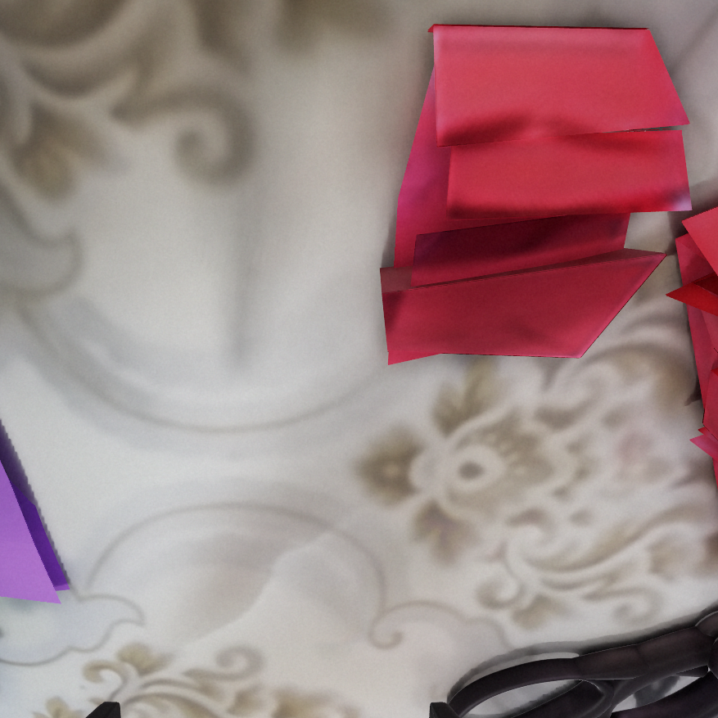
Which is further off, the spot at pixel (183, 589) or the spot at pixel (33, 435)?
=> That would be the spot at pixel (183, 589).
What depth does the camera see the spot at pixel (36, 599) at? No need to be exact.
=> Estimated at 15 cm.
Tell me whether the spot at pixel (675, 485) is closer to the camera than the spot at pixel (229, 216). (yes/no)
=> No
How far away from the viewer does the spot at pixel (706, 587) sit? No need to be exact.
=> I'd estimate 18 cm.
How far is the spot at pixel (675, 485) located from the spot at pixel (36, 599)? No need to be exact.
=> Around 22 cm, point to point.
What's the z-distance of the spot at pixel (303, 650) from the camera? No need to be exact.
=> It's roughly 18 cm from the lens.
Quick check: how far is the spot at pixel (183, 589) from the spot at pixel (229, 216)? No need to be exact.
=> Estimated: 13 cm.
